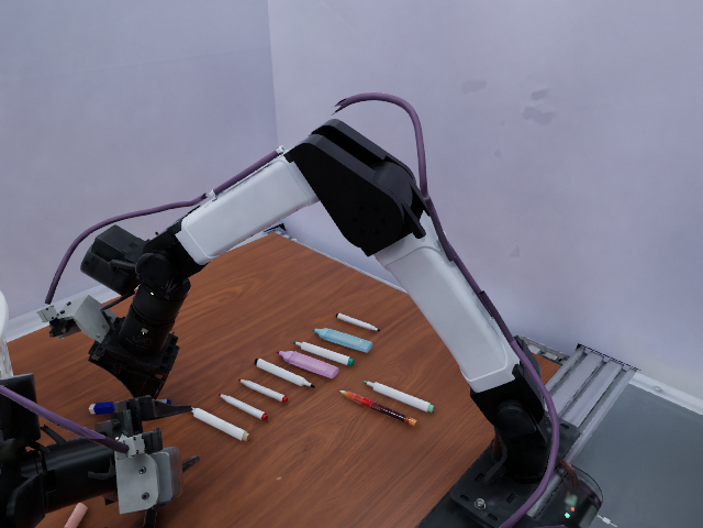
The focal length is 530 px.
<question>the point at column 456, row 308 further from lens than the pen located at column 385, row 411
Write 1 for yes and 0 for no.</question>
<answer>0</answer>
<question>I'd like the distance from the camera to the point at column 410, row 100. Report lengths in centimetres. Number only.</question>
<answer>93.3</answer>
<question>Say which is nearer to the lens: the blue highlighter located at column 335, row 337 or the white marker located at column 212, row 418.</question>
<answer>white marker</answer>
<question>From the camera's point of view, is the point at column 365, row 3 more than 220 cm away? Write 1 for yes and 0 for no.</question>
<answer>0</answer>
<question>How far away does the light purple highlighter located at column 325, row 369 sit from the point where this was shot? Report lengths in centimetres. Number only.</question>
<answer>80.7</answer>
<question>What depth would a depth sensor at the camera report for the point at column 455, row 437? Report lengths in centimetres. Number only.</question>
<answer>70.8</answer>
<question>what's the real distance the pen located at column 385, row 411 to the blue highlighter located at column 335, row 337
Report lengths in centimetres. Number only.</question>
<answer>17.8</answer>
